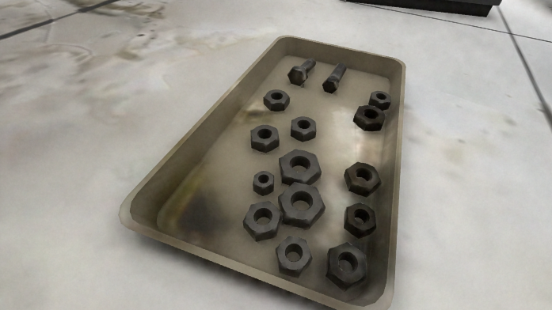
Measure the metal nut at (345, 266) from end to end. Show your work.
True span ≈ 1.4 cm
Edges: (326, 266), (366, 266)
Span in the image = 366 - 326 = 40 px
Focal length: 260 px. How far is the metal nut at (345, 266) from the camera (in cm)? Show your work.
Distance from the camera = focal length * true span / span in the image = 260 * 1.4 / 40 = 9.1 cm
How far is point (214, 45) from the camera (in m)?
0.221
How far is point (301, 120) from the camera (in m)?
0.147
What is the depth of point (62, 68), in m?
0.180
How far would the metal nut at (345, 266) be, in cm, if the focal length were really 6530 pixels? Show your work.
Distance from the camera = focal length * true span / span in the image = 6530 * 1.4 / 40 = 228.6 cm
